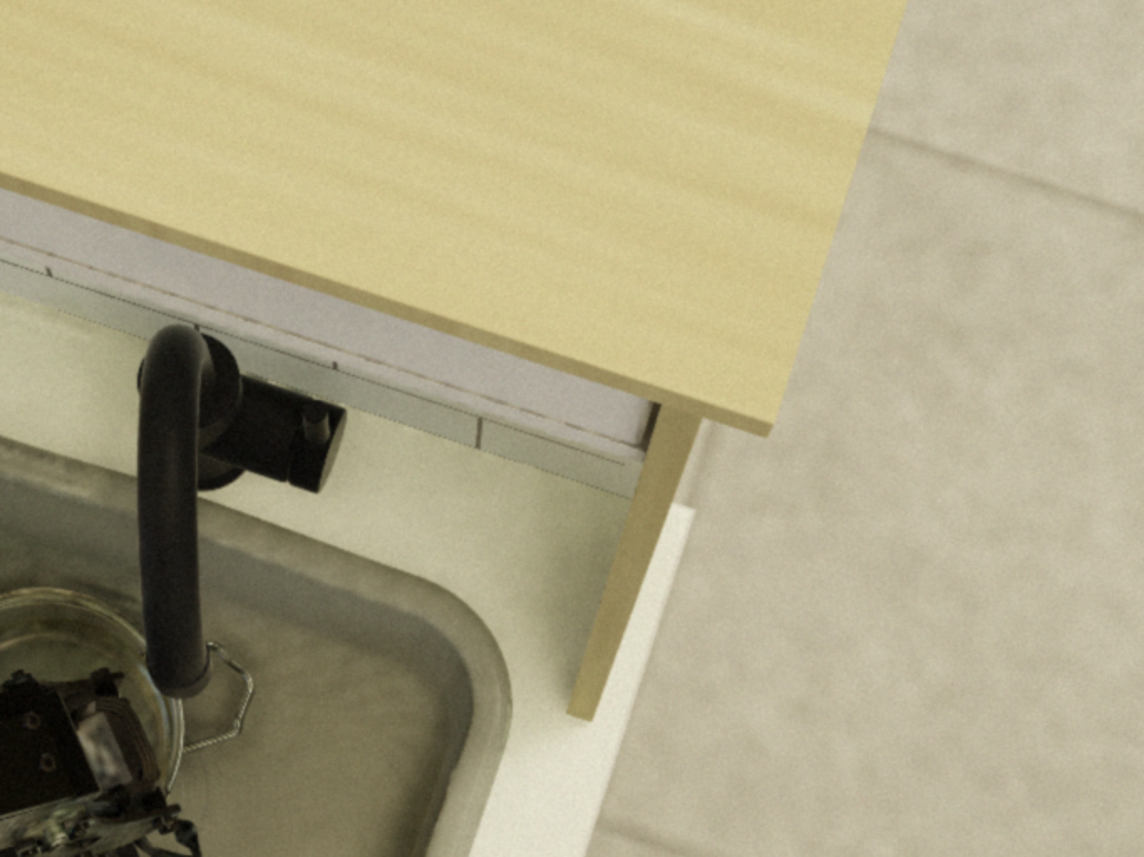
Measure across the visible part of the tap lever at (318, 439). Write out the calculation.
Actual span ≈ 2.9 cm
Opposite edges: (306, 490), (328, 402)
Span in the image = √((328 − 306)² + (490 − 402)²) = 91 px
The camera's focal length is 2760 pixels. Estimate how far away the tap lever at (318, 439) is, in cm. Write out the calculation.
Distance = focal length × actual span ÷ span in the image = 2760 × 2.9 ÷ 91 = 88.0 cm
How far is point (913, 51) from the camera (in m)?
1.716
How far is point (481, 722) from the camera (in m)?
0.887
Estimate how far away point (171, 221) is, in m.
0.483
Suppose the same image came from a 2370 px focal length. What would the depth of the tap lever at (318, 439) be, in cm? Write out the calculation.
Distance = focal length × actual span ÷ span in the image = 2370 × 2.9 ÷ 91 = 75.5 cm
